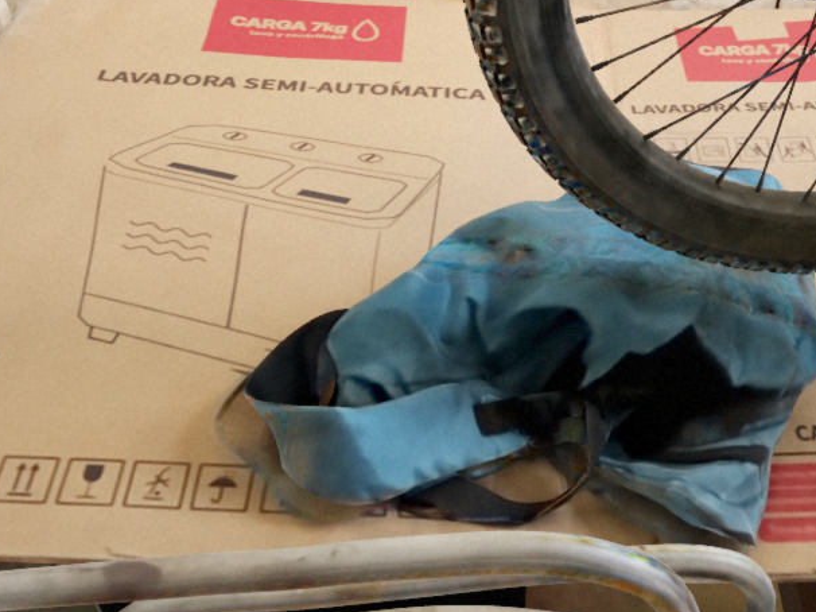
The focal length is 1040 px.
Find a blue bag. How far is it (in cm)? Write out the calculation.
Pixel: (509, 293)
Opposite edges: (285, 338), (813, 382)
Span in the image = √((813 − 285)² + (382 − 338)²) = 530 px
Physical span ≈ 43.0 cm
Depth = focal length × physical span ÷ span in the image = 1040 × 43.0 ÷ 530 = 84.4 cm
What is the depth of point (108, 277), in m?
0.971
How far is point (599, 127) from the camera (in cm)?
68.3
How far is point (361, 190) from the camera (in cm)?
108.9
